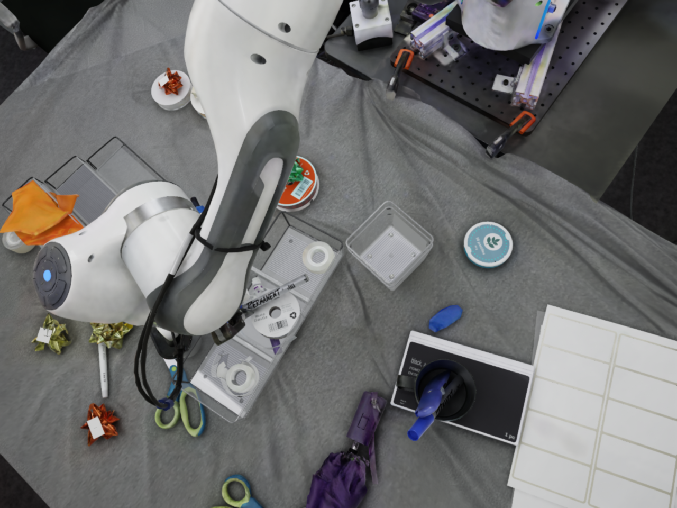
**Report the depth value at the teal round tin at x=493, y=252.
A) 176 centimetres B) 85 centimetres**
B

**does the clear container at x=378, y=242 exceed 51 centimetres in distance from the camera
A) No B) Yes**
B

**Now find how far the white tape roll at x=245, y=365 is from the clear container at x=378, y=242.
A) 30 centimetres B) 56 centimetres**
A

